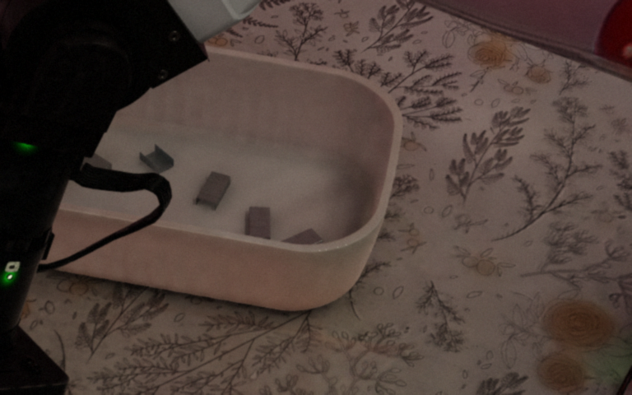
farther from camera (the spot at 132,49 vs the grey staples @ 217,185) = the grey staples @ 217,185
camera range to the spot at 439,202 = 94.5 cm
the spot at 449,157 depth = 97.8 cm
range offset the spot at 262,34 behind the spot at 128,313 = 20.5 cm
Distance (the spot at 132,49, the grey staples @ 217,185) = 38.8 cm
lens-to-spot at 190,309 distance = 86.2 cm
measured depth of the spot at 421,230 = 92.5 cm
